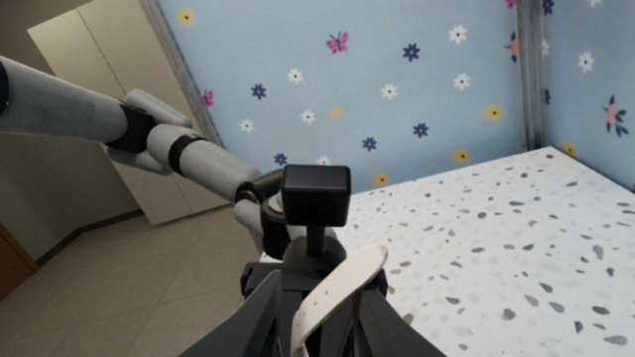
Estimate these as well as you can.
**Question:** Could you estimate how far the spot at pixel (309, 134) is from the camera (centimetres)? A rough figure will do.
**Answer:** 83cm.

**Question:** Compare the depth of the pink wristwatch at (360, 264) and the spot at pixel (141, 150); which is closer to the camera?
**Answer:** The pink wristwatch at (360, 264).

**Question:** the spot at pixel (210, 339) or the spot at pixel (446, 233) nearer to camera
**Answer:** The spot at pixel (210, 339).

